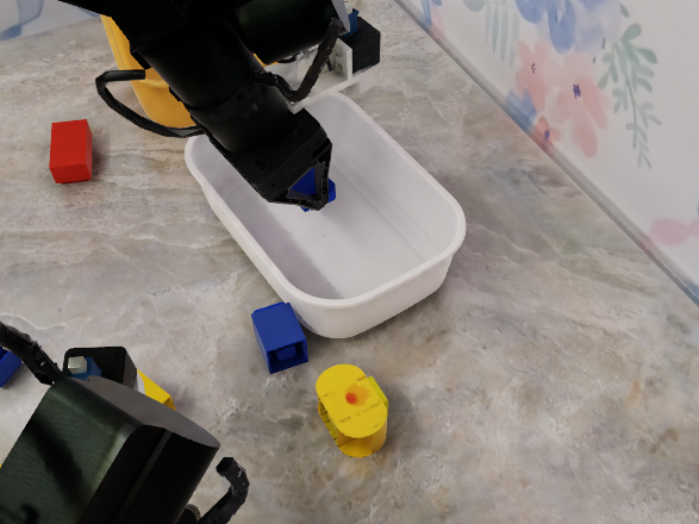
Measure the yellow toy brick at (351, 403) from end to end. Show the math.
Physical span ~ 7.0 cm
Endpoints: (330, 368), (378, 450)
Apparent span = sqrt((378 - 330)**2 + (450 - 368)**2) = 95 px
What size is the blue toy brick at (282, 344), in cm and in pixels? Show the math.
Physical span ~ 5.1 cm
Endpoints: (270, 306), (290, 367)
Apparent span = sqrt((290 - 270)**2 + (367 - 306)**2) = 64 px
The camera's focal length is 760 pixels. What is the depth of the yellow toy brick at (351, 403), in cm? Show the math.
Distance = focal length * physical span / apparent span = 760 * 7.0 / 95 = 56.0 cm
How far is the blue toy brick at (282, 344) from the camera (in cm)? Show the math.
Distance = focal length * physical span / apparent span = 760 * 5.1 / 64 = 60.6 cm
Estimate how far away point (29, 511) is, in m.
0.263
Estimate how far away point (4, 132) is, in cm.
75.1
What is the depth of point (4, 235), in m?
0.672
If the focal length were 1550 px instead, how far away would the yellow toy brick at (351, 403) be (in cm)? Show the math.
Distance = focal length * physical span / apparent span = 1550 * 7.0 / 95 = 114.2 cm
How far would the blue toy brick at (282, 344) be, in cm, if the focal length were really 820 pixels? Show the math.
Distance = focal length * physical span / apparent span = 820 * 5.1 / 64 = 65.3 cm
